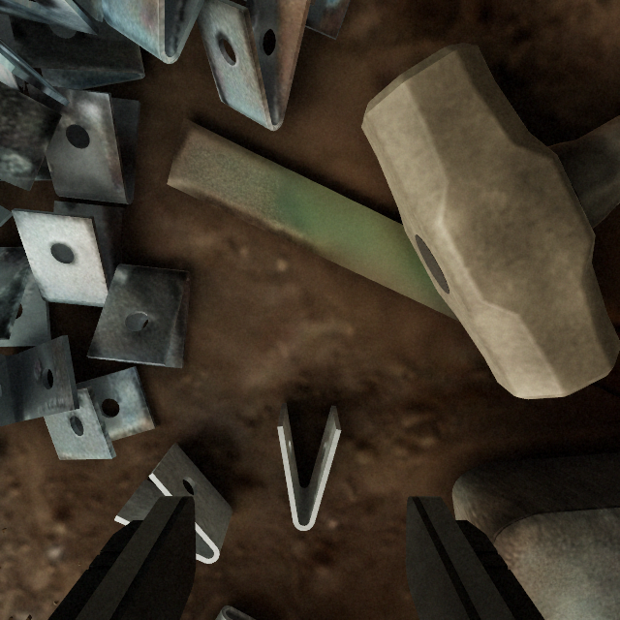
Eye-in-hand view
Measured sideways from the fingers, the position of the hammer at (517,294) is 2.7 in to the right.
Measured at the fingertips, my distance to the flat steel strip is 4.6 in.
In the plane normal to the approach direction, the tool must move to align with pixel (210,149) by 1.5 in to the left and 4.3 in up.
